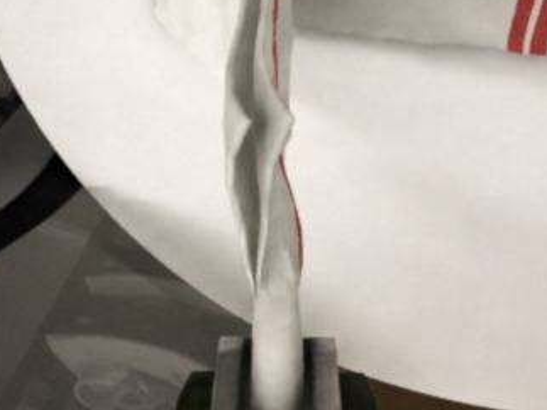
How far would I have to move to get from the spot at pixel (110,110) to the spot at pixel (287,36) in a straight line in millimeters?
Roughly 334 millimeters.
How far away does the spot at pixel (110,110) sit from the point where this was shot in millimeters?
That's 475 millimeters.
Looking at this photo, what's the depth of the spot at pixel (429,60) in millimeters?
That's 363 millimeters.
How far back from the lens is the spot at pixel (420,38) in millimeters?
Depth: 348 millimeters.
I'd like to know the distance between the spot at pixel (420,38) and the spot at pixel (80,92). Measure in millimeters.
Best guess: 287 millimeters.
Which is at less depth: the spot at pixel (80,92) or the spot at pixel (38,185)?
The spot at pixel (80,92), by the look of it.
